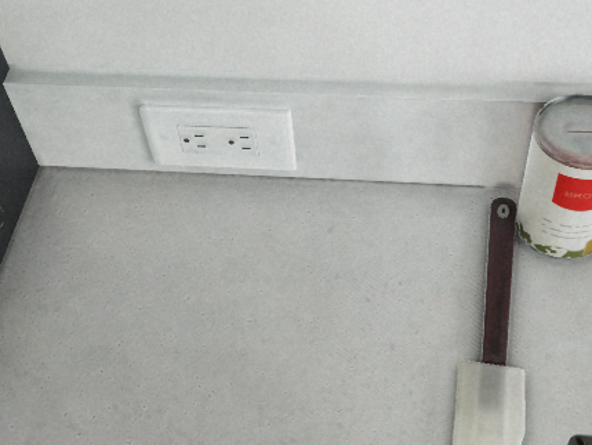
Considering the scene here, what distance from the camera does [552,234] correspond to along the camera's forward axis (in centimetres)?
71.2

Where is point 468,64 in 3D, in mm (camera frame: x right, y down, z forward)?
(135, -124, 714)

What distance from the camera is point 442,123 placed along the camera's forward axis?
0.735m

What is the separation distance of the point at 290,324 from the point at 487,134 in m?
0.222

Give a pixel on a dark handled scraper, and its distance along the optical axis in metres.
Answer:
(501,391), 0.652 metres

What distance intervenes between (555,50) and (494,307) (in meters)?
0.201

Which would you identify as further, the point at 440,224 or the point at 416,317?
the point at 440,224

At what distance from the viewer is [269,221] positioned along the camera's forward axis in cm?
78.0

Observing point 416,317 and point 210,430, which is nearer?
point 210,430

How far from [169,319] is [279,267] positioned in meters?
0.100

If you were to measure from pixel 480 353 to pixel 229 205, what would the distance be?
0.255 m

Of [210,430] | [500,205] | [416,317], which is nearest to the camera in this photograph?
[210,430]

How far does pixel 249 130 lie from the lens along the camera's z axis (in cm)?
75.9

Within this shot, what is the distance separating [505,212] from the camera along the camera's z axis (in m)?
0.758

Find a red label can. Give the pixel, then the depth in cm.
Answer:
[576,138], 66.7 cm

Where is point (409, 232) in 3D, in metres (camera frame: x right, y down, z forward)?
(0.095, 0.009, 0.762)

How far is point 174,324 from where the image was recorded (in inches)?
28.39

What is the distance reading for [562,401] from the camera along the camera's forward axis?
65.4 cm

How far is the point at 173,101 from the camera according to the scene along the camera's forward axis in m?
0.754
